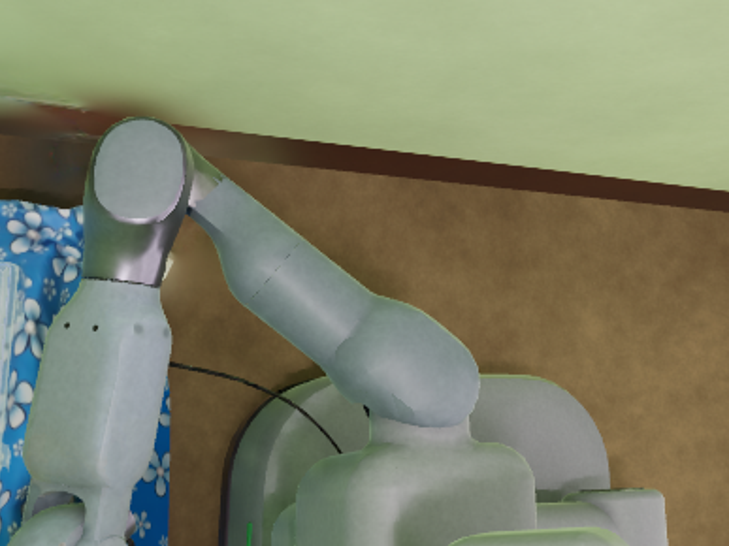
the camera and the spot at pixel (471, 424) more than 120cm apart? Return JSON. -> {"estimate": true}
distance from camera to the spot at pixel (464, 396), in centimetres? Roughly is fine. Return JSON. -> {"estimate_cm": 99}
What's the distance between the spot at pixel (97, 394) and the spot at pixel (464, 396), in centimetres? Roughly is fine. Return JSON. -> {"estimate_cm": 33}
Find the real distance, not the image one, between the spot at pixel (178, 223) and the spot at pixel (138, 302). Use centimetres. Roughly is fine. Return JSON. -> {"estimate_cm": 8}
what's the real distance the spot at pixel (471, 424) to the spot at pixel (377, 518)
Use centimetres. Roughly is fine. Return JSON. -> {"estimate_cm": 64}
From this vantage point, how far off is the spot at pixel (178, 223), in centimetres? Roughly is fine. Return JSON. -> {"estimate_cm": 98}
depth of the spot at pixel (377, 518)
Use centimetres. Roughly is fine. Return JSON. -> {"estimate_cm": 93}
